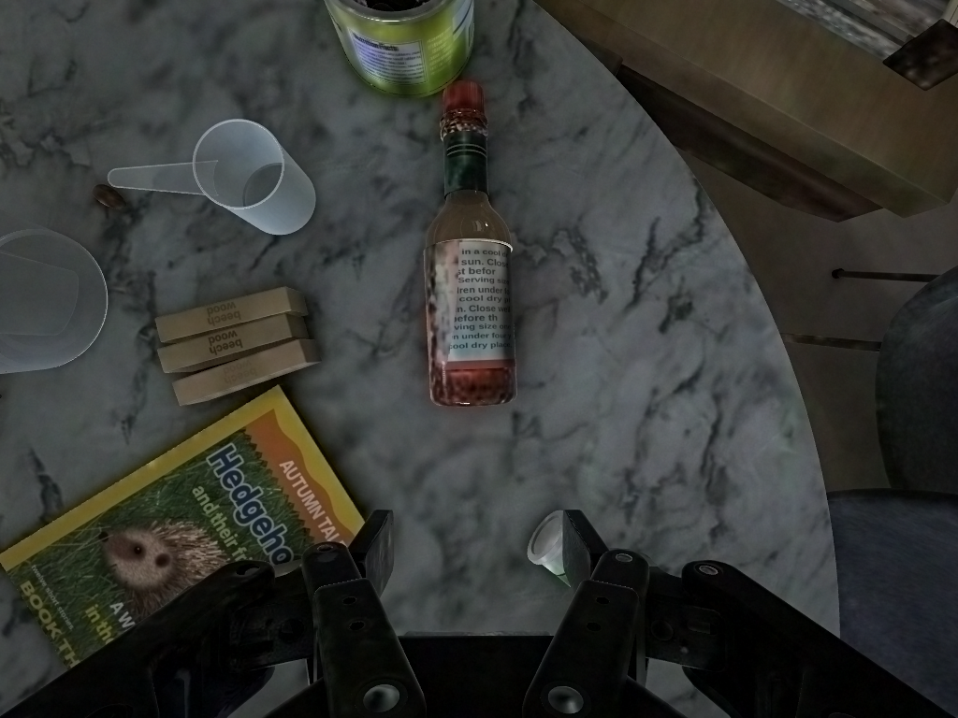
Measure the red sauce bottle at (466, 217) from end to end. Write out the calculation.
True size ~ 16.2 cm
Endpoints: (463, 108), (473, 406)
Size in pixels = sqrt((473 - 463)**2 + (406 - 108)**2) = 298 px
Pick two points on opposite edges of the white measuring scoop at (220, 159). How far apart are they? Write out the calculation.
True size ~ 4.2 cm
Endpoints: (209, 198), (233, 118)
Size in pixels = sqrt((233 - 209)**2 + (198 - 118)**2) = 84 px
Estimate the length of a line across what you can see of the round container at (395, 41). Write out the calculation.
True size ~ 7.6 cm
Endpoints: (343, 49), (472, 49)
Size in pixels = 472 - 343 = 129 px
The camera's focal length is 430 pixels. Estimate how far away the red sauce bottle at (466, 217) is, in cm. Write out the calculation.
Depth = focal length * true size / size in pixels = 430 * 16.2 / 298 = 23.4 cm
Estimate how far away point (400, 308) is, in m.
0.27
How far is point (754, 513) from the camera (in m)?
0.28
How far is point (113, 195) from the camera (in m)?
0.26
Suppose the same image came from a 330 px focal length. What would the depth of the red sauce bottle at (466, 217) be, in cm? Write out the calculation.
Depth = focal length * true size / size in pixels = 330 * 16.2 / 298 = 17.9 cm
